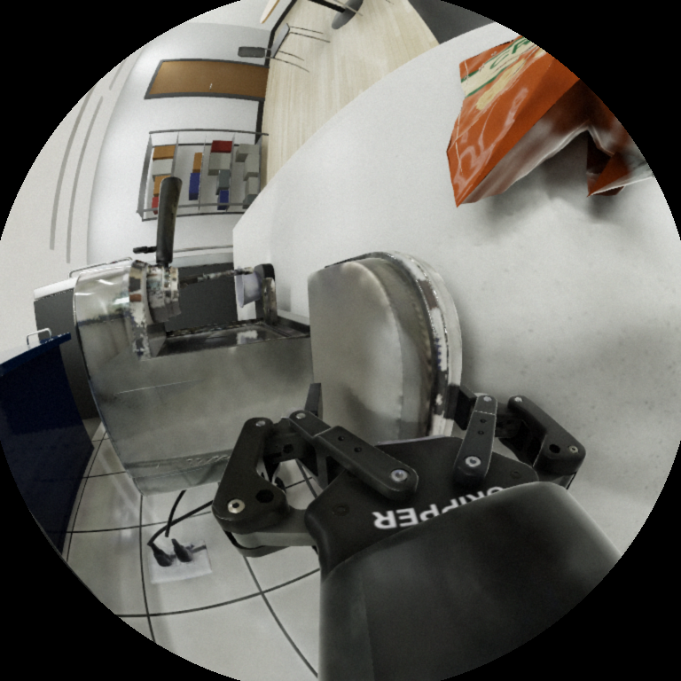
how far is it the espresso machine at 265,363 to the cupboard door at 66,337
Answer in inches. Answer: It comes to 25.6 inches.
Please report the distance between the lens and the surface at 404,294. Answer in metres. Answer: 0.121 metres, roughly.
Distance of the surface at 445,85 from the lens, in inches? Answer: About 4.0 inches from the camera.
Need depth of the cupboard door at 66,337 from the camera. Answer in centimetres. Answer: It's 35.1 centimetres away.
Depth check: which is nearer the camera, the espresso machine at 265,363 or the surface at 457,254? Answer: The surface at 457,254 is closer.
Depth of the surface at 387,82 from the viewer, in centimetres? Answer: Approximately 14.0 centimetres.
